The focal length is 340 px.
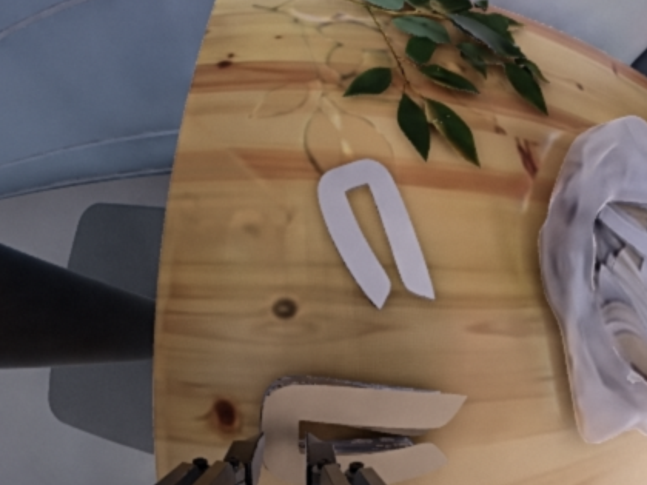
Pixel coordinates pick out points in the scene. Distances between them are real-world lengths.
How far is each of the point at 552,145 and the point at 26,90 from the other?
984 millimetres

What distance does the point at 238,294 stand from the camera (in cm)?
24.6

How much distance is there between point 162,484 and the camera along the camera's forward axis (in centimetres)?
8.3

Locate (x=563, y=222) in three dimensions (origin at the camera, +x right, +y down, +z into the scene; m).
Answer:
(0.193, -0.021, 0.233)

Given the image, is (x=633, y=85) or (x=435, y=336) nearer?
(x=435, y=336)

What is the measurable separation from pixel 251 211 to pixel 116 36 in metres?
0.54

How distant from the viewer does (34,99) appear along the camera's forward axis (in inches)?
22.50

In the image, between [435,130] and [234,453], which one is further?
[435,130]

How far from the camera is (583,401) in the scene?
207 mm

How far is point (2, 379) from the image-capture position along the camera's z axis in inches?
30.97

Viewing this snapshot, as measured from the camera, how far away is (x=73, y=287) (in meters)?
0.32

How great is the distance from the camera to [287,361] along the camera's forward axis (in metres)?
0.23

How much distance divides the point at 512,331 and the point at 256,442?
220mm

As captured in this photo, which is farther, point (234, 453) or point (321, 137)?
point (321, 137)

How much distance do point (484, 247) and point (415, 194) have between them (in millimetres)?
74

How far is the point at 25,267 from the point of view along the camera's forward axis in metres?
0.24

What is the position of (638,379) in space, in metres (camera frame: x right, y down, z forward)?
(0.249, 0.095, 0.174)

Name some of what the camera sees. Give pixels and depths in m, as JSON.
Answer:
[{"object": "green leafy branch", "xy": [465, 20], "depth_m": 0.318}, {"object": "white bag", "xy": [620, 157], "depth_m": 0.202}]
